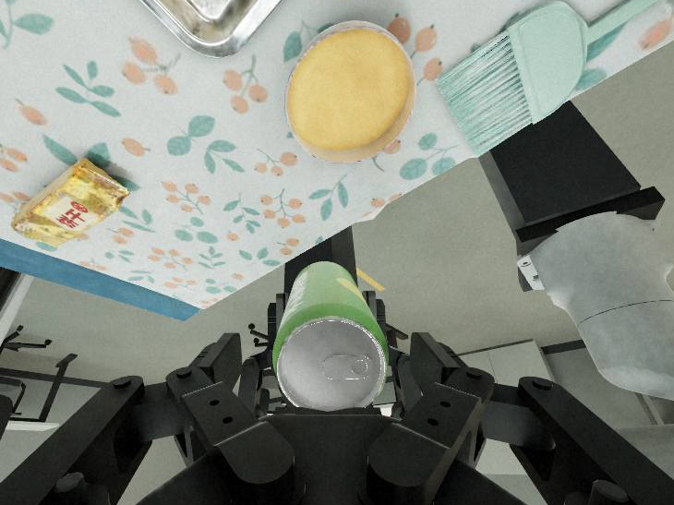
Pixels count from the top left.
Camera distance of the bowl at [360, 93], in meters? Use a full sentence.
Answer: The camera sees the bowl at [360, 93] at a depth of 0.298 m.
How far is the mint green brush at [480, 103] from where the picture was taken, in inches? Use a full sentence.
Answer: The distance between the lens and the mint green brush at [480, 103] is 13.8 in.
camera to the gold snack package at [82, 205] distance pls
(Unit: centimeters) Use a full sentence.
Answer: Seen from the camera, the gold snack package at [82, 205] lies at a depth of 35.6 cm.
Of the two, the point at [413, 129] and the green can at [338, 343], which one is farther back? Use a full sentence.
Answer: Looking at the point at [413, 129] and the green can at [338, 343], the one further back is the point at [413, 129].
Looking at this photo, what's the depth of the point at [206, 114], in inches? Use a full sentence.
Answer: The point at [206, 114] sits 13.1 in from the camera.
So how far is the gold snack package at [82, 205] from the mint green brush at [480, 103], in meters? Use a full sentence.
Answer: The Euclidean distance from the gold snack package at [82, 205] to the mint green brush at [480, 103] measures 0.484 m.
